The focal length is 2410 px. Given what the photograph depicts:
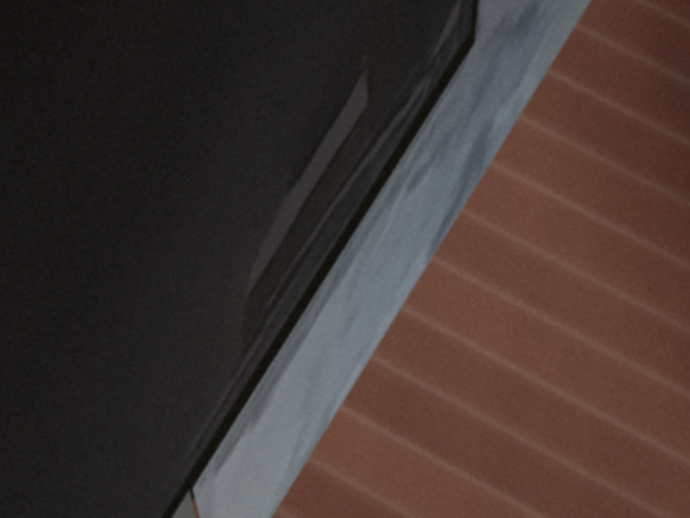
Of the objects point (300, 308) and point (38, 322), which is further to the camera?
point (300, 308)

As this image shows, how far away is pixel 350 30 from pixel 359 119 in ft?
0.364

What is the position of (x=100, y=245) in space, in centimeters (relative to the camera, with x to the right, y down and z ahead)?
(-9.8, -0.6, 96.3)

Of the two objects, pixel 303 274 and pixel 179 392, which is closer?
pixel 179 392

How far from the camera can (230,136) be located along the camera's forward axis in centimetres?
105.6

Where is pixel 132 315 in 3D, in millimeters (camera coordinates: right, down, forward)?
(-93, 24, 1054)

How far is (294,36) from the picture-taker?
42.16 inches

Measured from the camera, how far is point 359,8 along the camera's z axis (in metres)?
1.149

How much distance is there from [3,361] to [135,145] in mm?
99

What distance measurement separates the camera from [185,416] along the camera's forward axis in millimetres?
1230

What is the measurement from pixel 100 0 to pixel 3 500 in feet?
0.888

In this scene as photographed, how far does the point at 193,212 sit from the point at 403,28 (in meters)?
0.233

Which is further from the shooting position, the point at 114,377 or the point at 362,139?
the point at 362,139

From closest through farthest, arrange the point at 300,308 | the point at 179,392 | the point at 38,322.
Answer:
the point at 38,322 < the point at 179,392 < the point at 300,308

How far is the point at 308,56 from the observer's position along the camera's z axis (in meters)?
1.108

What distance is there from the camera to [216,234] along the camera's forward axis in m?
1.114

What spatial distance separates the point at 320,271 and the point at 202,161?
0.569 metres

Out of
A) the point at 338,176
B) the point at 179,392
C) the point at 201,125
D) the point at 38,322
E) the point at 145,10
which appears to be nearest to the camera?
the point at 145,10

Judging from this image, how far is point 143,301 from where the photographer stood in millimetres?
1058

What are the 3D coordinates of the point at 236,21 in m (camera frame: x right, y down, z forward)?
(-0.044, -0.097, 0.983)

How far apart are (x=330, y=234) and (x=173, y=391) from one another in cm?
18.1

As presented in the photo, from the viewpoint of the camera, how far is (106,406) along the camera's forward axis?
1087 millimetres

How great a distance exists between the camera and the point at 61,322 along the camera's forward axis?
967 millimetres
